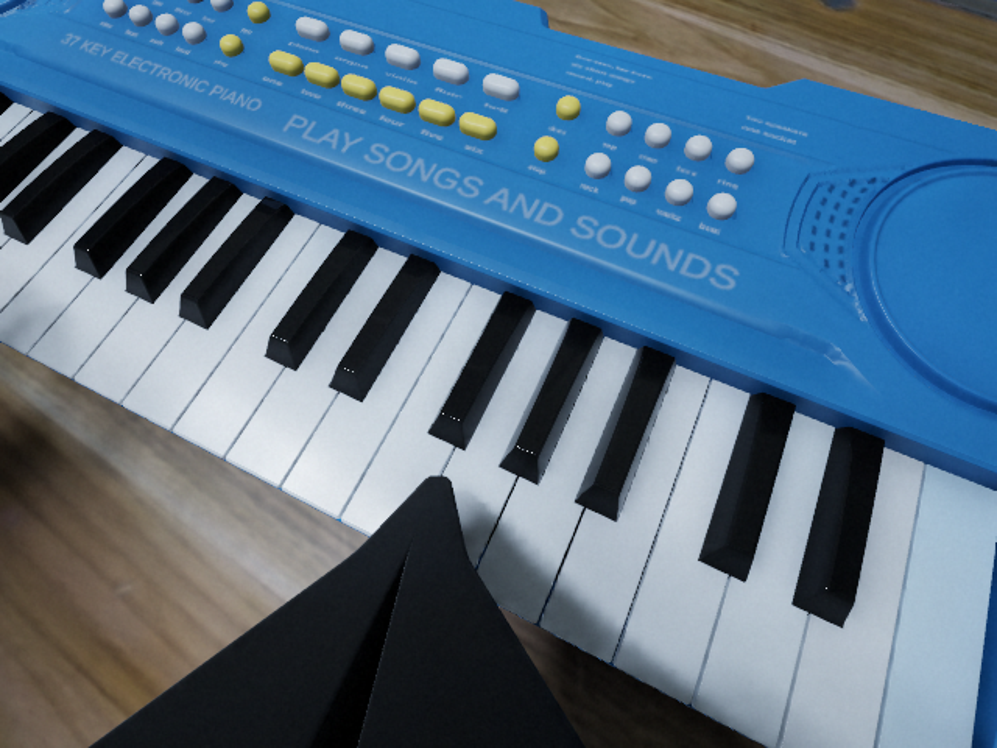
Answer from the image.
Input: Required end-effector translation to pixel 608,468, in metres? Leave out the unit. Positive means right and down and forward.
Output: [0.036, -0.002, 0.008]
Input: Would the gripper still be short of pixel 734,256 after advancing 0.02 m in the direction it points?
Output: yes
Input: How far must the arm move sideways so the gripper is aligned with pixel 734,256, in metres? Leave out the unit. Count right as positive.
Output: 0.069
Input: How far do I shift left or right to line up with pixel 21,112, in metres? Leave out the unit. Use signs: + is right.
Output: -0.146
